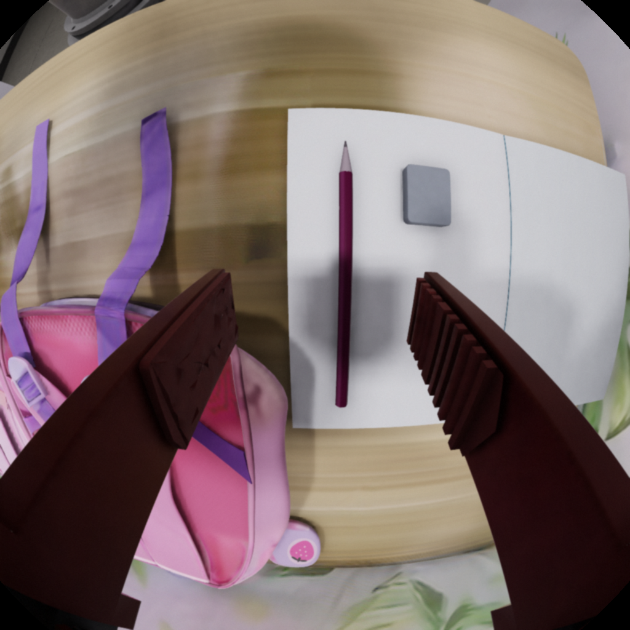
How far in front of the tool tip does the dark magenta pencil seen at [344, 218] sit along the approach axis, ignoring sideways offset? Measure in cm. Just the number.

9

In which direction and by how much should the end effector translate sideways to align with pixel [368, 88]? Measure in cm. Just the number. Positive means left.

-3

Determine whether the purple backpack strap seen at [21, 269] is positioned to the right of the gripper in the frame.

no

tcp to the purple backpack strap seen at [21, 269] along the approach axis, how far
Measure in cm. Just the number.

6

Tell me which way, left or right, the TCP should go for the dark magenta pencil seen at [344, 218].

right

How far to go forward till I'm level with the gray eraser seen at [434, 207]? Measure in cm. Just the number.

9

